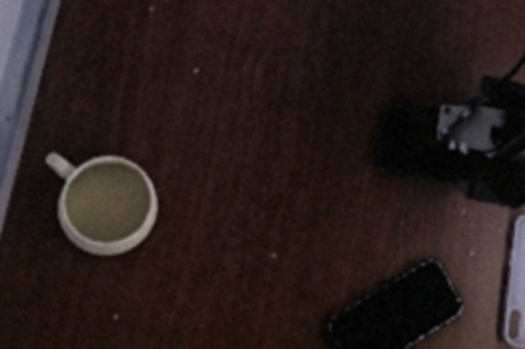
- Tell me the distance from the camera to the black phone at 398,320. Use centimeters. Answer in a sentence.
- The black phone at 398,320 is at a depth of 123 centimetres.
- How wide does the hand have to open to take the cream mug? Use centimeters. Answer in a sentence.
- The span of the cream mug from edge to edge is 10 centimetres.
